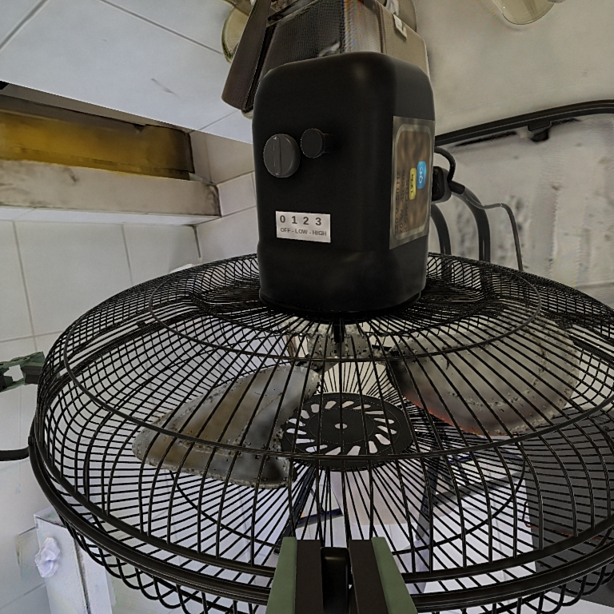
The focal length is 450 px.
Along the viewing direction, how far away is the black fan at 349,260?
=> 26.5 centimetres.
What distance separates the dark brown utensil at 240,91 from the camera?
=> 48.0 centimetres.
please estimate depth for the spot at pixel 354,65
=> 24.1 centimetres.
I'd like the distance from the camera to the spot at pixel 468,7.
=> 52.1 centimetres.
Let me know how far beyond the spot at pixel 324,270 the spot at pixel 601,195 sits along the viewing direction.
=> 19.7 centimetres.
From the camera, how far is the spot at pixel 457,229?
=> 55.9 centimetres.
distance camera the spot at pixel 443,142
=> 54.3 centimetres.
